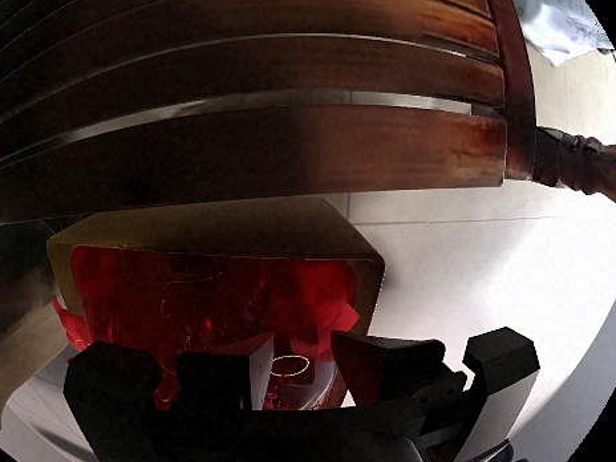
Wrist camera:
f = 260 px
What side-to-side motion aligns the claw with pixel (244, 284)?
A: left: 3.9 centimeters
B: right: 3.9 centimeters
A
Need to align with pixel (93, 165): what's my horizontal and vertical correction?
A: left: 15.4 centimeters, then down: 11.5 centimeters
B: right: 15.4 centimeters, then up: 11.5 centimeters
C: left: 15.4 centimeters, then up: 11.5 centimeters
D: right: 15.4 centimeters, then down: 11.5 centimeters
C
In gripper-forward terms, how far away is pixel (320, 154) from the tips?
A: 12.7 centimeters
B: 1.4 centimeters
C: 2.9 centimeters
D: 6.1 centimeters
B
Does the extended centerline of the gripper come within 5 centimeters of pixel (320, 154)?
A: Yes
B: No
B
